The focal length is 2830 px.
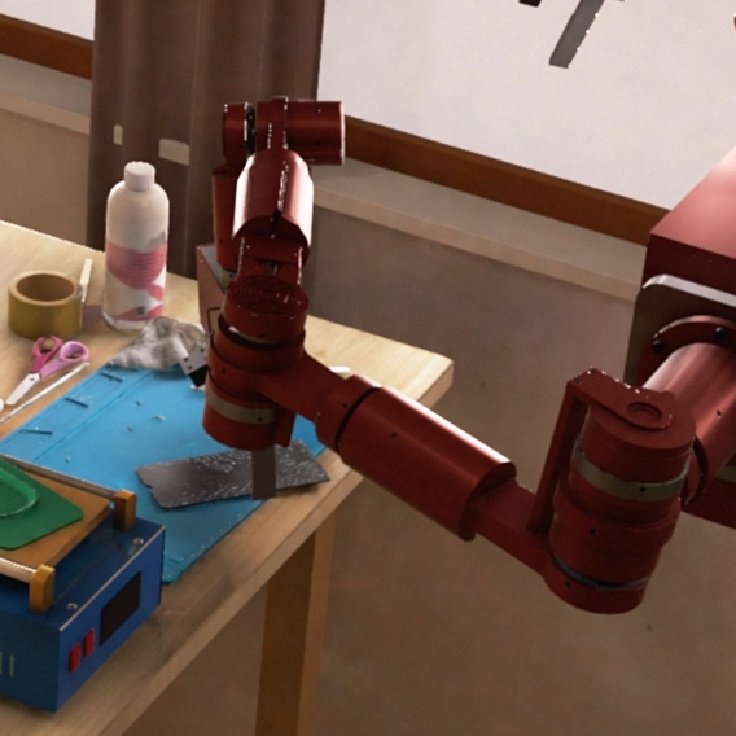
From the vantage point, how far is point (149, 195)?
8.743 feet

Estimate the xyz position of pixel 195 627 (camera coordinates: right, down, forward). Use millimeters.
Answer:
(-142, 214, 2325)

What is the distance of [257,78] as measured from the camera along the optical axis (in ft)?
9.466

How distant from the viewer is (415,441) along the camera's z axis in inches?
79.10

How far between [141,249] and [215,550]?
385mm

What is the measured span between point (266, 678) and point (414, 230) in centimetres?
48.1

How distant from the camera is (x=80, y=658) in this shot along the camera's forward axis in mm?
2191

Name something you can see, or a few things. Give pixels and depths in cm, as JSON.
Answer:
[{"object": "black phone", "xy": [219, 474], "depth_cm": 250.5}, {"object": "pink handled scissors", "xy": [40, 373], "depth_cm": 262.8}]

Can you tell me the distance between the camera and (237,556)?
2.408 metres

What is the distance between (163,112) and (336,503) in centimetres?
58.9

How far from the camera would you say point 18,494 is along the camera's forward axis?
2242 millimetres

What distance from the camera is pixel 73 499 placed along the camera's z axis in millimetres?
2247

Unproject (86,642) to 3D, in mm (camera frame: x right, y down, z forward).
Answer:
(-218, 212, 2185)

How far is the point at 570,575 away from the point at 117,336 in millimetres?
883

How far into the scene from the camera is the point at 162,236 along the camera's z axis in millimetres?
2686
